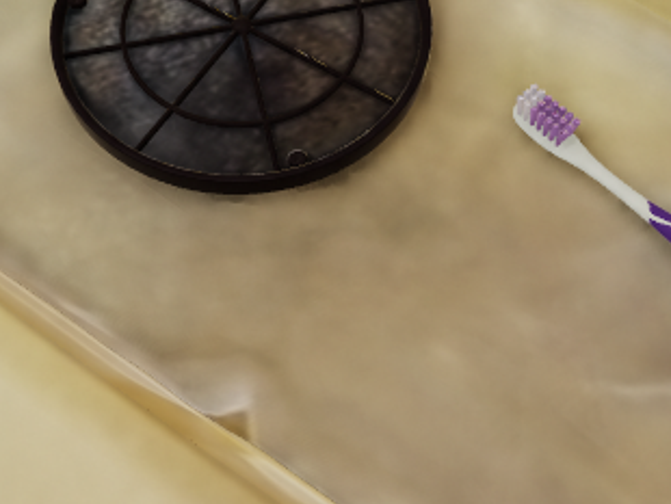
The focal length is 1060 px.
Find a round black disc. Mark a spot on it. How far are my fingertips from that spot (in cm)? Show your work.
Where the fingertips would meet: at (387, 370), depth: about 7.5 cm
Round black disc: at (161, 1), depth: about 48.5 cm
Ahead = object depth - fingertip depth = 48.5 - 7.5 = 41.0 cm
Right of the fingertips: about -7.8 cm
Down from the fingertips: about -14.9 cm
Distance = sqrt(ahead^2 + right^2 + down^2) = sqrt(41.0^2 + (-7.8)^2 + (-14.9)^2) = 44.3 cm
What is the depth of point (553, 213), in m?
0.45
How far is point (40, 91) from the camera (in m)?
0.47
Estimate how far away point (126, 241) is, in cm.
44.0
